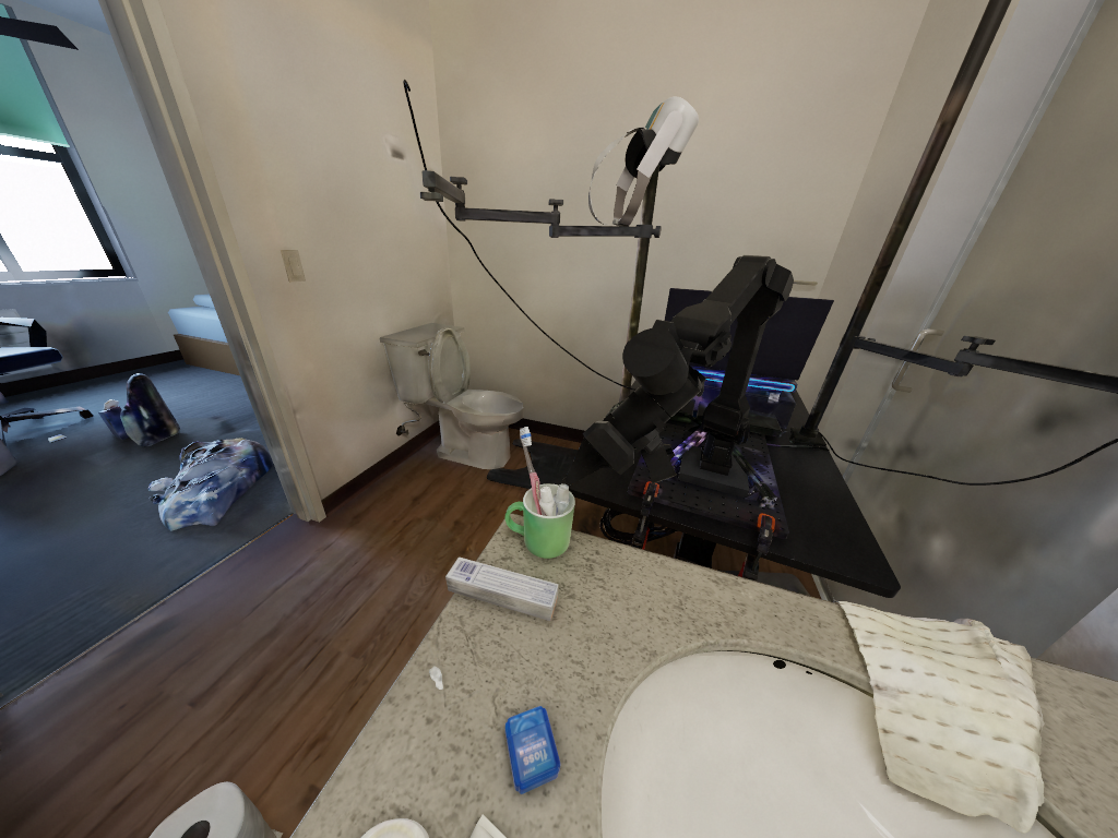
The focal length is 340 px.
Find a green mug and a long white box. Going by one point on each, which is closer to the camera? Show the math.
Green mug: at (548, 540), depth ~ 49.4 cm
Long white box: at (527, 591), depth ~ 43.2 cm
Compare the depths: 43.2 < 49.4
Closer to the camera: long white box
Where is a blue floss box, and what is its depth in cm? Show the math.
Position in the image: (528, 768)
Edges: (508, 755), (555, 744)
Size in the image = sqrt((555 - 508)**2 + (755 - 744)**2) = 48 px
Actual size ~ 4.2 cm
Depth = focal length * actual size / size in the image = 340 * 4.2 / 48 = 29.8 cm
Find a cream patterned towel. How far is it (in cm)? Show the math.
Position in the image: (927, 679)
Edges: (879, 732), (1034, 684)
Size in the image = sqrt((1034 - 879)**2 + (732 - 684)**2) = 162 px
Actual size ~ 17.2 cm
Depth = focal length * actual size / size in the image = 340 * 17.2 / 162 = 36.1 cm
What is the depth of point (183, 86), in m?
0.980
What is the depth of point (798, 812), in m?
0.379
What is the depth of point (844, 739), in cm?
41.1
